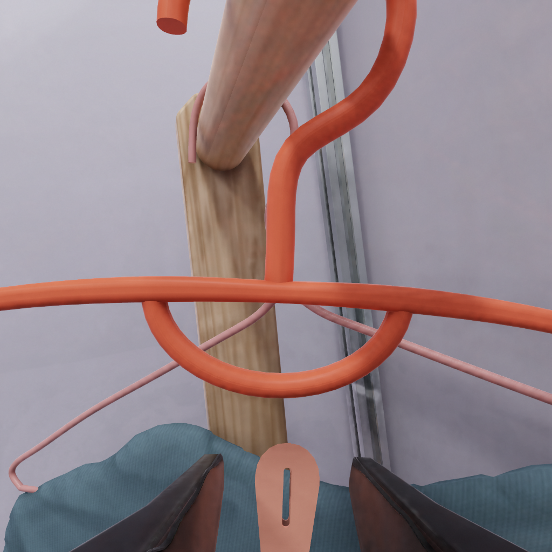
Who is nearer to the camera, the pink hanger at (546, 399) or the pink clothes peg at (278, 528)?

the pink clothes peg

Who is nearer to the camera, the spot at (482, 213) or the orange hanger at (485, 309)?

the orange hanger at (485, 309)

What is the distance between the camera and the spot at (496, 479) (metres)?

0.145 metres

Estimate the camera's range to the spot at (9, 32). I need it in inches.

15.7 inches

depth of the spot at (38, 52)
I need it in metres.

0.407 metres

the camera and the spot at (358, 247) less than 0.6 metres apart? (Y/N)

Y

